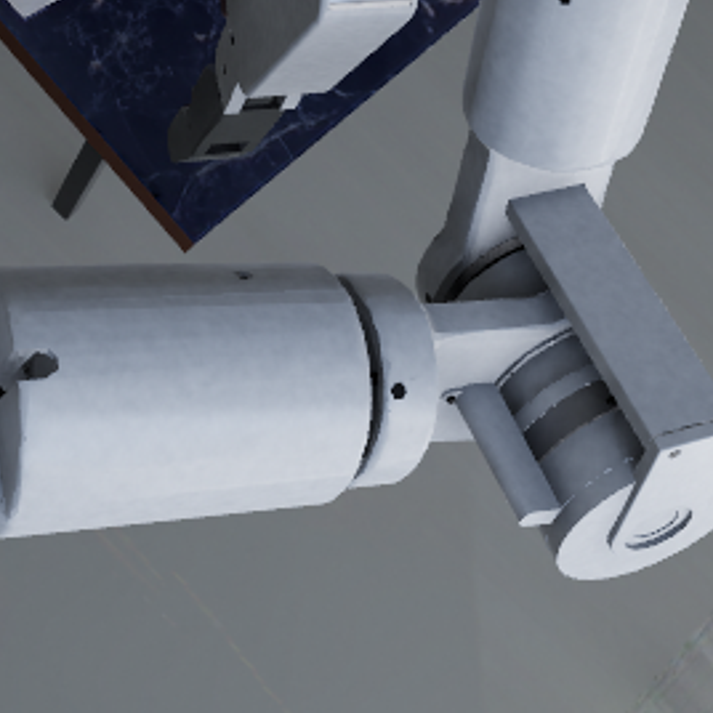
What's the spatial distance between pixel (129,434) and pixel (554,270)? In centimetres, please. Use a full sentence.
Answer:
The Euclidean distance from pixel (129,434) to pixel (554,270) measures 19 cm.
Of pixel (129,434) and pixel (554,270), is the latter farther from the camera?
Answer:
Yep
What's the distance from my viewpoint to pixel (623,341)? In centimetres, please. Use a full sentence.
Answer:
In this image, the depth of pixel (623,341) is roughly 52 cm.
